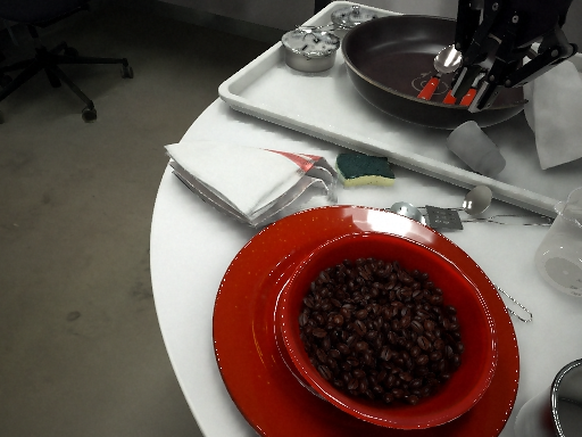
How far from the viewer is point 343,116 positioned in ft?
1.90

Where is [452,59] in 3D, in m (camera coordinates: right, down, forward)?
(0.283, -0.277, 0.683)

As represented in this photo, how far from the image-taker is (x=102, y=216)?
141.5 cm

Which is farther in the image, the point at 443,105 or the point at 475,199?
the point at 443,105

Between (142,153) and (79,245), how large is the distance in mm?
511

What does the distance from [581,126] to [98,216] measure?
141.0 cm

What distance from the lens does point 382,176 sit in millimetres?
474

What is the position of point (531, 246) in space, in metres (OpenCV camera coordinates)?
(0.262, 0.030, 0.427)

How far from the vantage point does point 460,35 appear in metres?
0.42

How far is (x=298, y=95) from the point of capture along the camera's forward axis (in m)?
0.61

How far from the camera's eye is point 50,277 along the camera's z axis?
1235 mm

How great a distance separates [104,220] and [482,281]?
1342mm

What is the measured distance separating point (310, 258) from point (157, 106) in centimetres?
181.1

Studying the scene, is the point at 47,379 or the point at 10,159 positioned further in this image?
the point at 10,159

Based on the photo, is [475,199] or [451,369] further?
[475,199]

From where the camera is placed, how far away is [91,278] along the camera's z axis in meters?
1.24

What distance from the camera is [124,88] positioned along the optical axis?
2.02 metres
